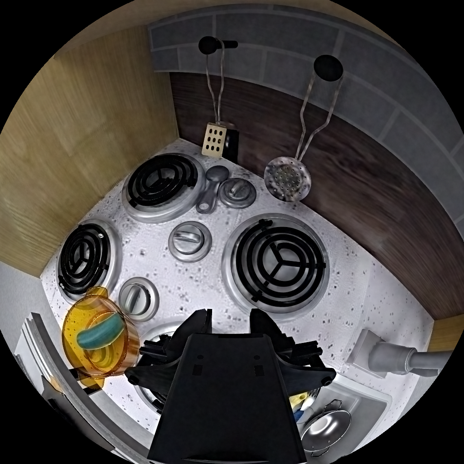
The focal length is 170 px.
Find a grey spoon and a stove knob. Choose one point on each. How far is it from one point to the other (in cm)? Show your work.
Grey spoon: at (209, 193), depth ≈ 23.4 cm
Stove knob: at (241, 188), depth ≈ 23.1 cm
Difference in the image plane ≈ 4.5 cm
Depth difference = 23.4 − 23.1 = 0.3 cm
Straight-line distance = √(difference in the image plane² + depth difference²) = √(4.5² + 0.3²) = 4.5 cm
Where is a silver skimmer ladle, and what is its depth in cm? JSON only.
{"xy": [301, 186], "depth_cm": 15.3}
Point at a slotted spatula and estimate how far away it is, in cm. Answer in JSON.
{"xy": [216, 154], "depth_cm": 18.3}
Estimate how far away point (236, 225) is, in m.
0.219
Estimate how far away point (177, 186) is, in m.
0.219
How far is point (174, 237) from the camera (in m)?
0.189
